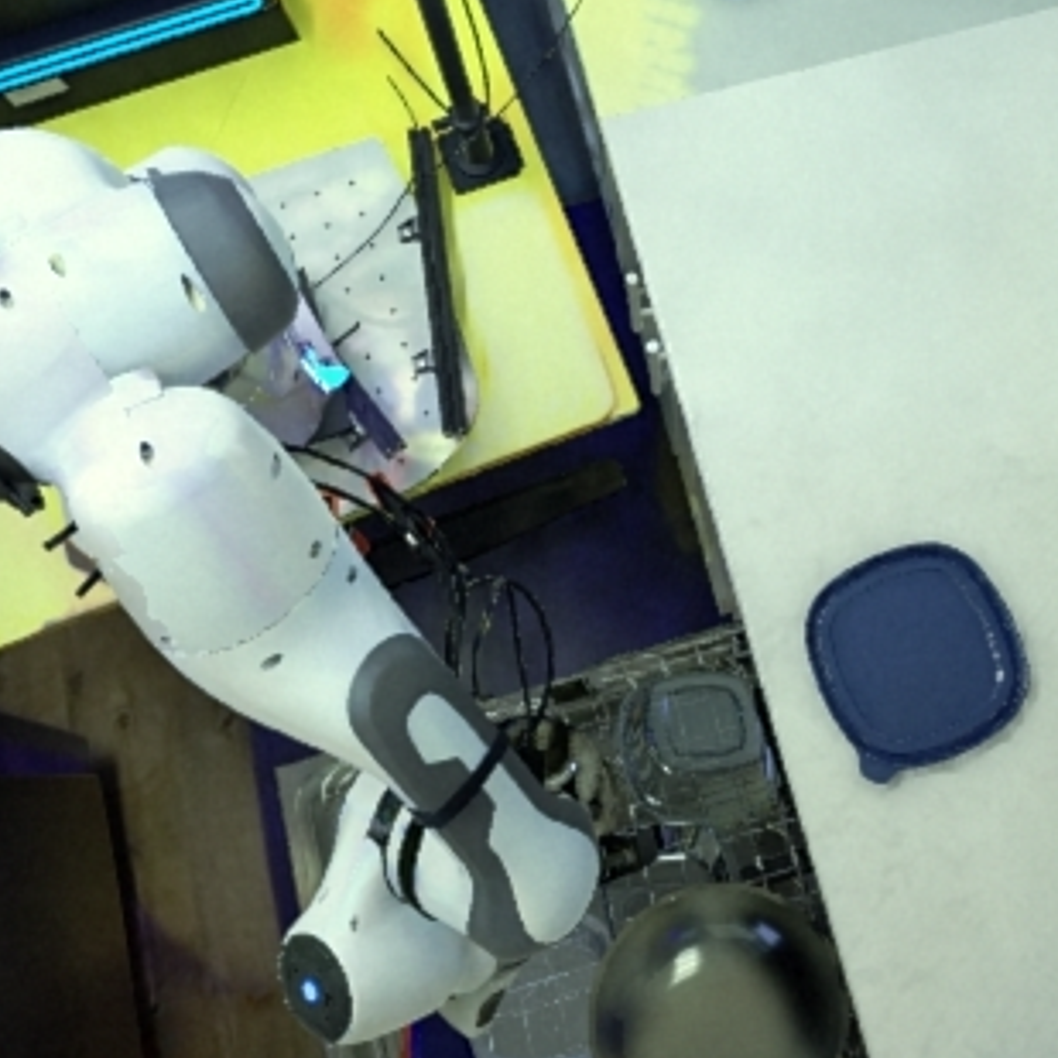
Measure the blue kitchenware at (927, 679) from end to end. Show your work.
True size ≈ 18.5 cm
Edges: (867, 558), (964, 752)
Size in the image = √((964 - 867)² + (752 - 558)²) = 217 px
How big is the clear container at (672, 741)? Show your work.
True size ≈ 16.3 cm
Edges: (670, 674), (715, 821)
Size in the image = √((715 - 670)² + (821 - 674)²) = 154 px
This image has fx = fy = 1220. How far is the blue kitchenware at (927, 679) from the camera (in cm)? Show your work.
Depth = focal length × true size / size in the image = 1220 × 18.5 / 217 = 104.0 cm
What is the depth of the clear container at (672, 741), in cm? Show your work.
Depth = focal length × true size / size in the image = 1220 × 16.3 / 154 = 129.1 cm
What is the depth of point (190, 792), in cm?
190.3
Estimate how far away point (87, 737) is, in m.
1.927
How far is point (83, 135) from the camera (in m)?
1.397
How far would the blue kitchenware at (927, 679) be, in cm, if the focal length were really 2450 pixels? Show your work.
Depth = focal length × true size / size in the image = 2450 × 18.5 / 217 = 208.9 cm
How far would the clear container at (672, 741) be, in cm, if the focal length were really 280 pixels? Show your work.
Depth = focal length × true size / size in the image = 280 × 16.3 / 154 = 29.6 cm
